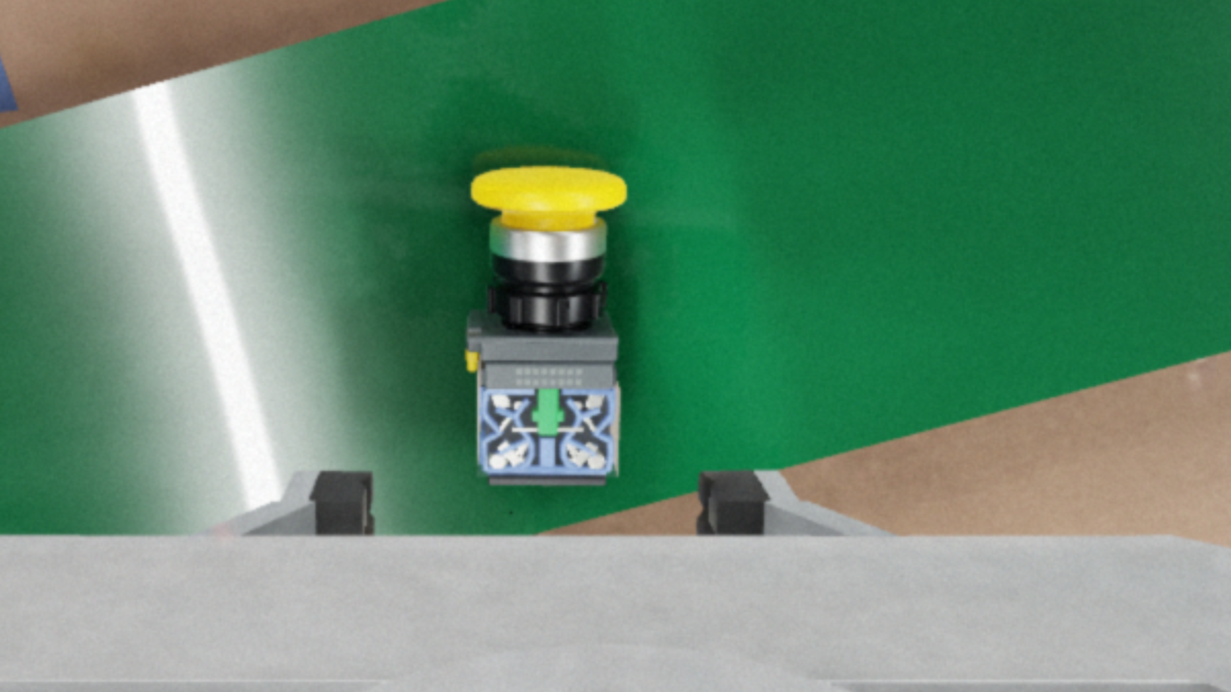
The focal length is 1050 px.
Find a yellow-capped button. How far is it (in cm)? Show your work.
Pixel: (554, 328)
Edges: (540, 485), (549, 167)
Size in pixels = sqrt((549 - 540)^2 + (485 - 167)^2) = 318 px
Physical size: about 8.0 cm
Distance from the camera = focal length * physical size / size in pixels = 1050 * 8.0 / 318 = 26.4 cm
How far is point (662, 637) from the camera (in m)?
0.124
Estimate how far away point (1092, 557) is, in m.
0.142
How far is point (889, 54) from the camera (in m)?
0.283
